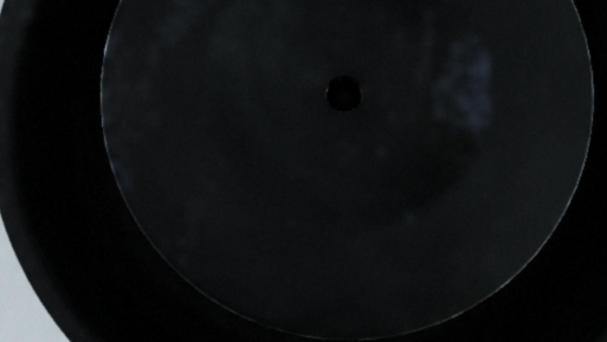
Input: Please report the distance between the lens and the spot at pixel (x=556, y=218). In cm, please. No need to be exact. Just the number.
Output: 14
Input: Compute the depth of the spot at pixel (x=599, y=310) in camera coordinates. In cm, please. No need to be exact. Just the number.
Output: 15
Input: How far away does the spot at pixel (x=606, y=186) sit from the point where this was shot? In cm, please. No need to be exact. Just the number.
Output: 17
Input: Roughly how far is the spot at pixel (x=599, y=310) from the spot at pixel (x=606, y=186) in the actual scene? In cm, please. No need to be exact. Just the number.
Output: 3
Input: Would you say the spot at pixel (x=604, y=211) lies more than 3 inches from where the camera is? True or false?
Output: true
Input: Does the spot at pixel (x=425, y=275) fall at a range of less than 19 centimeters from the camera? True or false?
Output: true
